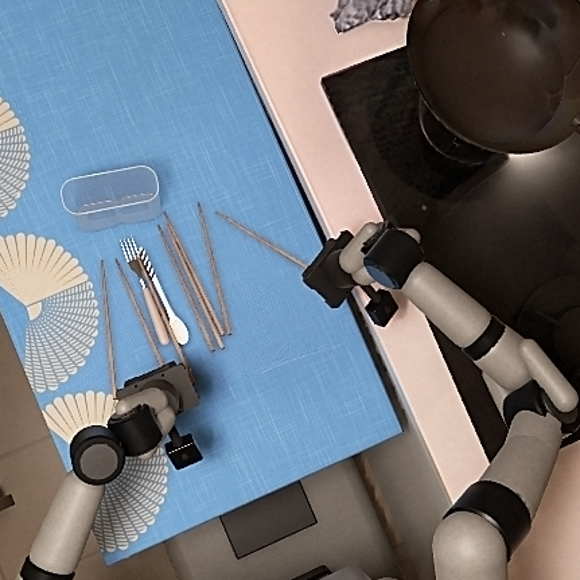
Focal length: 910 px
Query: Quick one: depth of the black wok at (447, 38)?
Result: Roughly 4.9 feet.
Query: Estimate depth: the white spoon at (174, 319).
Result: Roughly 5.0 feet.
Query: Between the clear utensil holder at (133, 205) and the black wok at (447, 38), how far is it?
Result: Roughly 1.9 feet.
